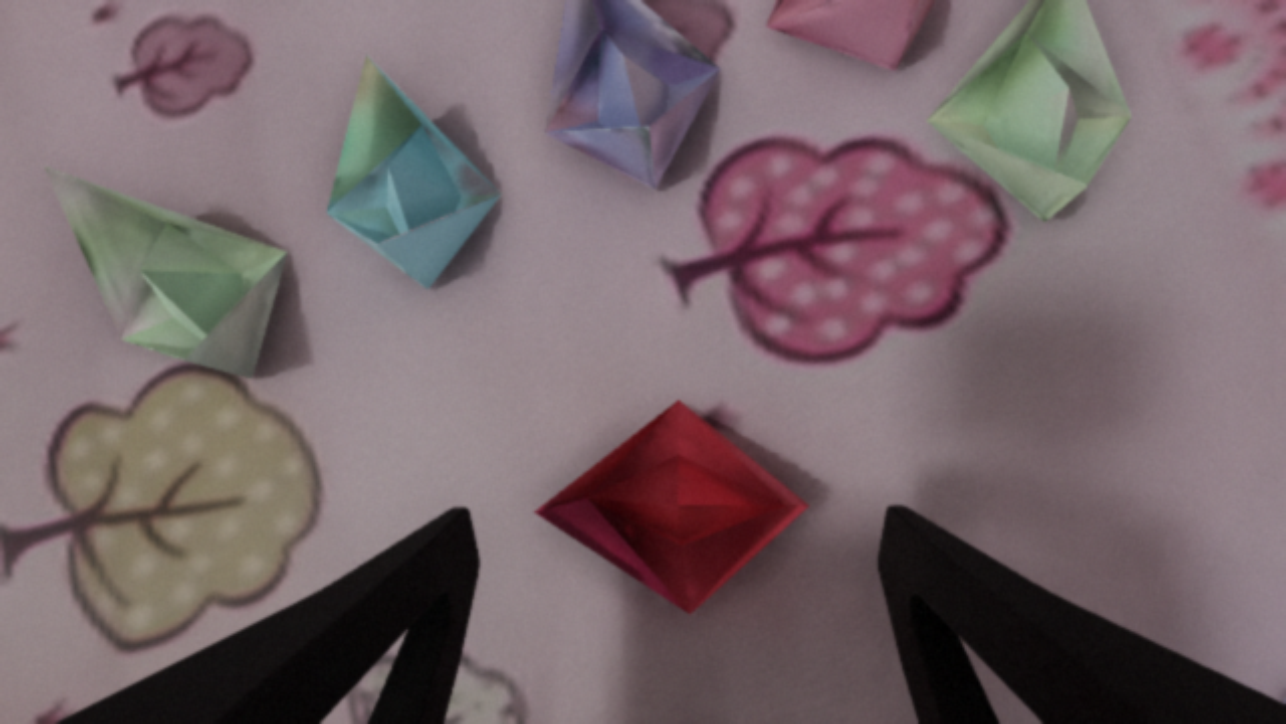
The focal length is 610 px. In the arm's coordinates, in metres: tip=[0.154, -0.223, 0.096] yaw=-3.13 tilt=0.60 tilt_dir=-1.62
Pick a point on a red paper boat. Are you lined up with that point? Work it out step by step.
Red paper boat: pixel (672, 519)
Going straight down, the gripper lands at: (669, 512)
Offset right in the picture ≈ 0.000 m
Offset up in the picture ≈ -0.003 m
Picture right, in the arm's axes = (cos(yaw), sin(yaw)) = (cos(-3.13), sin(-3.13)) = (-1.000, -0.012)
Picture up, in the arm's axes = (-sin(yaw), cos(yaw)) = (0.012, -1.000)
Move = offset right * picture right + offset up * picture up = 0.000 * (-1.000, -0.012) + (-0.003) * (0.012, -1.000) = (0.000, 0.003) m
Goal = tip + move = (0.154, -0.223) + (0.000, 0.003) = (0.154, -0.220) m
Distance to move = sqrt(0.000^2 + 0.003^2) = 0.003 m
Lined up (within 0.02 m)? 0.003 < 0.02, so yes
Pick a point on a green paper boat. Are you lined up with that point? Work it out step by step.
Green paper boat: pixel (1043, 69)
Going straight down, the gripper lands at: (669, 512)
Offset right in the picture ≈ 0.093 m
Offset up in the picture ≈ 0.107 m
Picture right, in the arm's axes = (cos(yaw), sin(yaw)) = (cos(-3.13), sin(-3.13)) = (-1.000, -0.012)
Picture up, in the arm's axes = (-sin(yaw), cos(yaw)) = (0.012, -1.000)
Move = offset right * picture right + offset up * picture up = 0.093 * (-1.000, -0.012) + 0.107 * (0.012, -1.000) = (-0.092, -0.108) m
Goal = tip + move = (0.154, -0.223) + (-0.092, -0.108) = (0.062, -0.331) m
Distance to move = sqrt((-0.092)^2 + (-0.108)^2) = 0.142 m
Lined up (within 0.02 m)? 0.142 >= 0.02, so no
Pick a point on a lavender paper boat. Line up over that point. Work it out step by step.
Lavender paper boat: pixel (603, 89)
Going straight down, the gripper lands at: (669, 512)
Offset right in the picture ≈ -0.017 m
Offset up in the picture ≈ 0.114 m
Picture right, in the arm's axes = (cos(yaw), sin(yaw)) = (cos(-3.13), sin(-3.13)) = (-1.000, -0.012)
Picture up, in the arm's axes = (-sin(yaw), cos(yaw)) = (0.012, -1.000)
Move = offset right * picture right + offset up * picture up = -0.017 * (-1.000, -0.012) + 0.114 * (0.012, -1.000) = (0.018, -0.114) m
Goal = tip + move = (0.154, -0.223) + (0.018, -0.114) = (0.172, -0.337) m
Distance to move = sqrt(0.018^2 + (-0.114)^2) = 0.115 m
Already lined up (within 0.02 m)? 0.115 >= 0.02, so no
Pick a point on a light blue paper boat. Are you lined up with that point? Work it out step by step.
Light blue paper boat: pixel (382, 196)
Going straight down, the gripper lands at: (669, 512)
Offset right in the picture ≈ -0.083 m
Offset up in the picture ≈ 0.089 m
Picture right, in the arm's axes = (cos(yaw), sin(yaw)) = (cos(-3.13), sin(-3.13)) = (-1.000, -0.012)
Picture up, in the arm's axes = (-sin(yaw), cos(yaw)) = (0.012, -1.000)
Move = offset right * picture right + offset up * picture up = -0.083 * (-1.000, -0.012) + 0.089 * (0.012, -1.000) = (0.084, -0.088) m
Goal = tip + move = (0.154, -0.223) + (0.084, -0.088) = (0.238, -0.311) m
Distance to move = sqrt(0.084^2 + (-0.088)^2) = 0.122 m
Lined up (within 0.02 m)? 0.122 >= 0.02, so no
